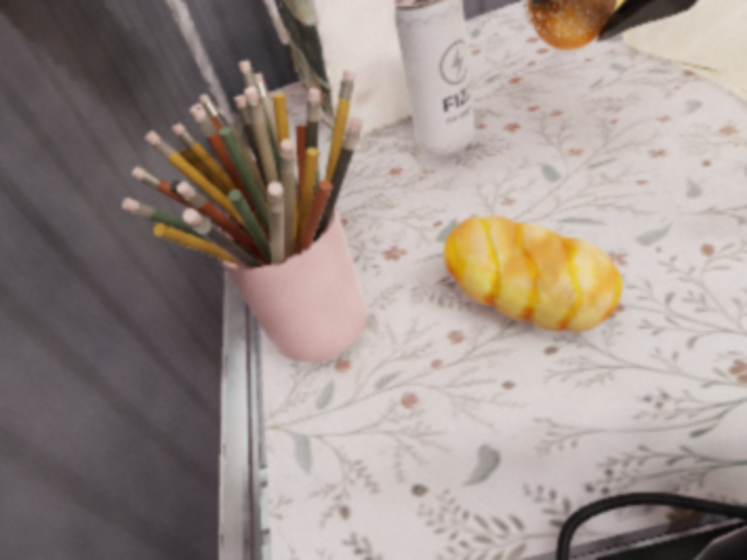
The true width of the striped bread roll at x=543, y=262 is 6.1 cm.
When the striped bread roll at x=543, y=262 and the white drink can are compared by camera distance, the farther is the white drink can.
Measured from the camera, the pink cup is 31.5 cm away.
